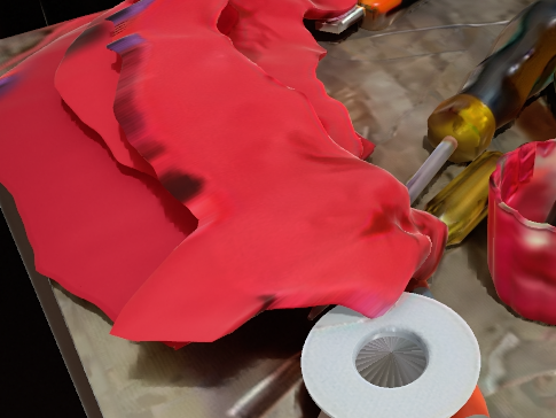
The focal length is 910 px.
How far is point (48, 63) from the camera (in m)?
0.44
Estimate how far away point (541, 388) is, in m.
0.31
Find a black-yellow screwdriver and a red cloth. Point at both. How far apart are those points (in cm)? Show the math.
Black-yellow screwdriver: pixel (539, 53), depth ≈ 41.6 cm
Red cloth: pixel (200, 169), depth ≈ 31.4 cm
Offset across the image ≈ 14.9 cm
Depth offset = 41.6 − 31.4 = 10.2 cm
Straight-line distance = √(offset across the image² + depth offset²) = √(14.9² + 10.2²) = 18.1 cm
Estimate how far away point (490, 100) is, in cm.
39.6
